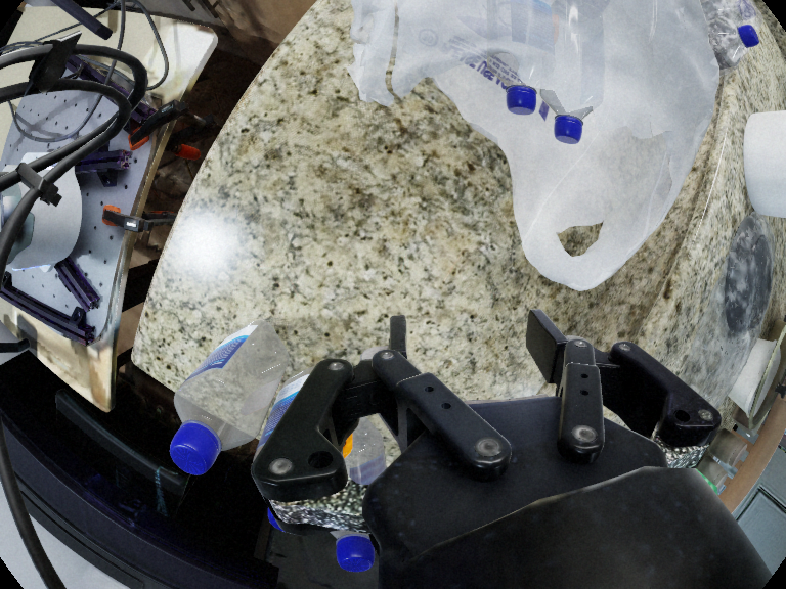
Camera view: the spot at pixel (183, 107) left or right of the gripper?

left

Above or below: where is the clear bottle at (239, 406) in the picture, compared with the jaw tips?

below

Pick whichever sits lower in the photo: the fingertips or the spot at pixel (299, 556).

the spot at pixel (299, 556)

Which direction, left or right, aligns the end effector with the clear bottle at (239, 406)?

left

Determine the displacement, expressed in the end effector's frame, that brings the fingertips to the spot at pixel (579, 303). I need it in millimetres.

right: 189 millimetres / down: 60 millimetres / forward: 185 millimetres

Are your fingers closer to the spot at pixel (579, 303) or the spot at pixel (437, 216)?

the spot at pixel (437, 216)

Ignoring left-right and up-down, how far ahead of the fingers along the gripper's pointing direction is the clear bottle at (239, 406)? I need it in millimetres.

7 millimetres

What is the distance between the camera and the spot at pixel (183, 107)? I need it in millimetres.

316 millimetres

